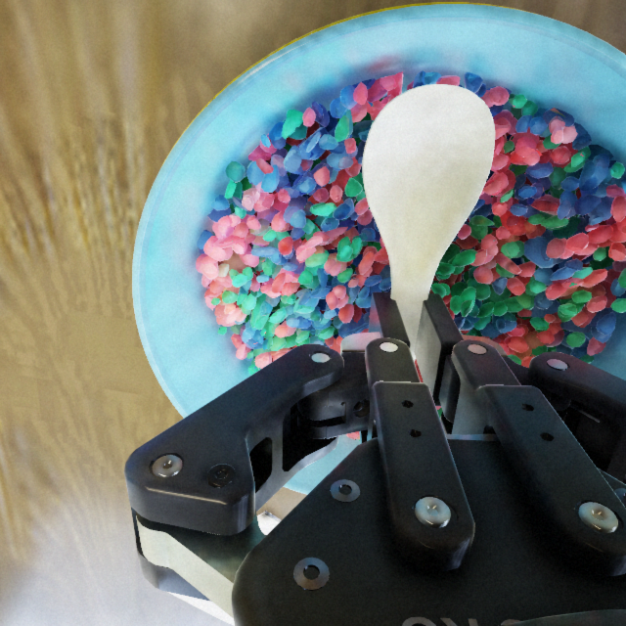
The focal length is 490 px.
Checking: how far is pixel (337,208) from the white spoon at (438,151)? Roughly is fine. Write numbers in words.

Three centimetres

Looking at this photo, is pixel (1,181) or pixel (238,182) farther from where the picture was taken?

Pixel (1,181)

More than 30 centimetres between the camera and the white spoon at (438,151)? Yes or no?

No

Pixel (337,208) or pixel (488,578), farther from camera?

Pixel (337,208)

Give the range difference of pixel (603,15) relative to pixel (474,374). Roughly is fine. Write numbers in words.

Five centimetres

I'd like to know the distance between pixel (474,374) and pixel (488,578). Roughly is fine. Write numbers in words.

Five centimetres

does pixel (389,45) exceed 30 centimetres in distance from the camera
Yes or no?

No

